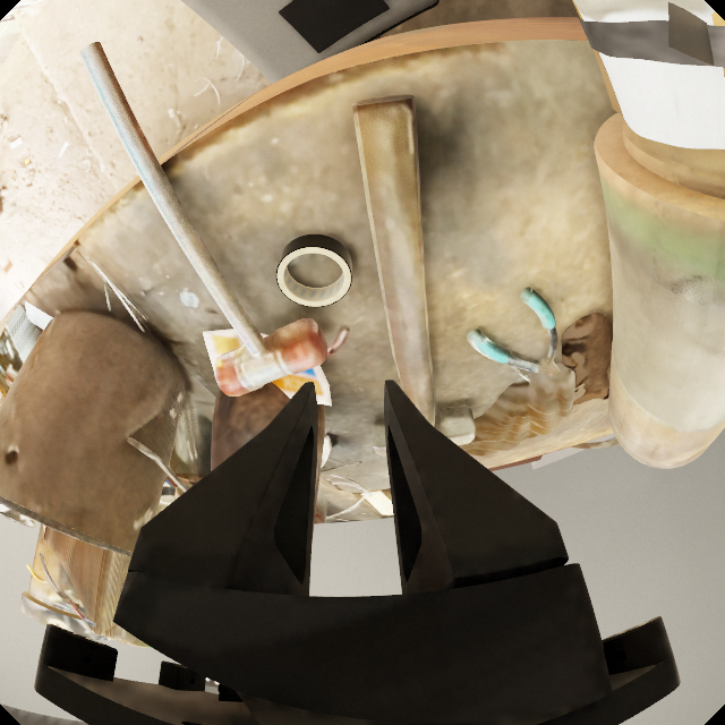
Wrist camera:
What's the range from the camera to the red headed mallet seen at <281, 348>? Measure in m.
around 0.223 m

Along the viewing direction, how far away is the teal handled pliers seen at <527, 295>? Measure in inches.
around 8.9 in

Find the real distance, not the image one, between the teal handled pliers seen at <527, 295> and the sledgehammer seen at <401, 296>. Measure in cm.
around 10.0 cm

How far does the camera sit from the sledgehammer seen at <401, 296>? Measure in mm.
around 198 mm

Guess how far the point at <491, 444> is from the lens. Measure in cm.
around 39.0 cm

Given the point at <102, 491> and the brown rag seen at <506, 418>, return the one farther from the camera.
the brown rag seen at <506, 418>

